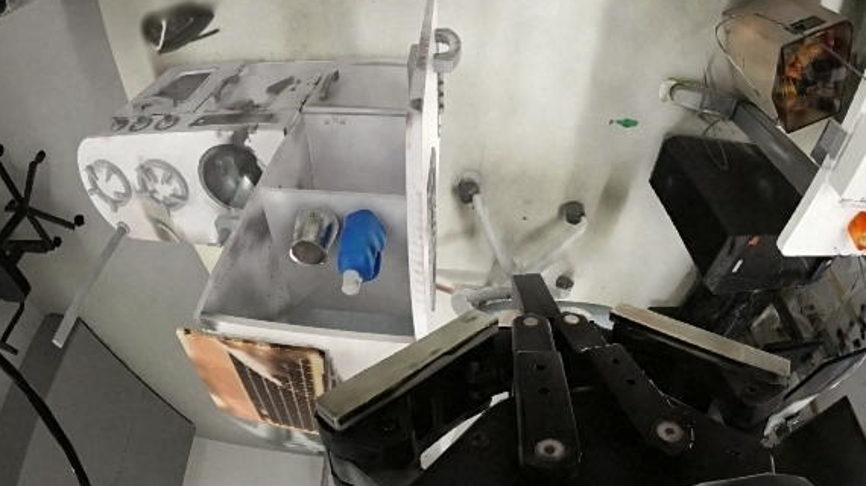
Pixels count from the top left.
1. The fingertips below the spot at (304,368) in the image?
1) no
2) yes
1)
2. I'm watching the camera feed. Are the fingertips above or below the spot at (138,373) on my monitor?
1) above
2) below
1)
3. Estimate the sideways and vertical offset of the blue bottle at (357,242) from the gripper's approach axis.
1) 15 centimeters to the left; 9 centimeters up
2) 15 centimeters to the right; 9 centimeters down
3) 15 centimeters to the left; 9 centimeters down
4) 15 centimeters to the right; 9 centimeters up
3)
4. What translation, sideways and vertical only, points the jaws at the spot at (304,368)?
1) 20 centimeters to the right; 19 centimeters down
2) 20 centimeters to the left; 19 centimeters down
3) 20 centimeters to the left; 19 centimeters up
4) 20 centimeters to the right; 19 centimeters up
2)
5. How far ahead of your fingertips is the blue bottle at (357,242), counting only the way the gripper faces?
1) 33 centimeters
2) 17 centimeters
1)
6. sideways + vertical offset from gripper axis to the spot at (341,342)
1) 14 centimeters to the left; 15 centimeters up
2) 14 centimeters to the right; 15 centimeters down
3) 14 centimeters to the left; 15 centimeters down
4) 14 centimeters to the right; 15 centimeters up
3)
